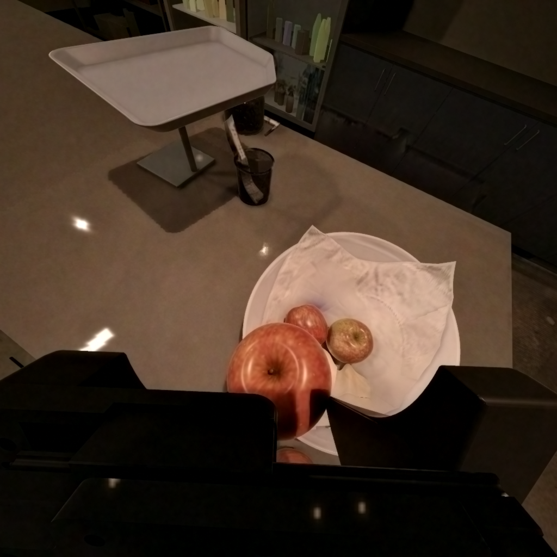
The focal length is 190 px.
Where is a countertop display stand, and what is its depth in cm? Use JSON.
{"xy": [210, 66], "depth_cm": 35.7}
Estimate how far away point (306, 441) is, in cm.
24.7
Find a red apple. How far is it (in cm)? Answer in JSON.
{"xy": [260, 356], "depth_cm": 13.8}
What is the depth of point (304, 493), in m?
0.023
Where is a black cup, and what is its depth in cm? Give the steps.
Pixel: (258, 187)
Endpoints: (237, 177), (271, 177)
Apparent size = 271 − 237 = 34 px
True size ≈ 8.6 cm
Depth = focal length × true size ÷ apparent size = 190 × 8.6 ÷ 34 = 48.1 cm
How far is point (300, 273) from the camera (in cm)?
34.8
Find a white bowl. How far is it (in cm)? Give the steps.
Pixel: (364, 248)
Endpoints: (332, 239), (418, 260)
Apparent size = √((418 − 332)² + (260 − 239)²) = 89 px
True size ≈ 13.8 cm
Depth = focal length × true size ÷ apparent size = 190 × 13.8 ÷ 89 = 29.5 cm
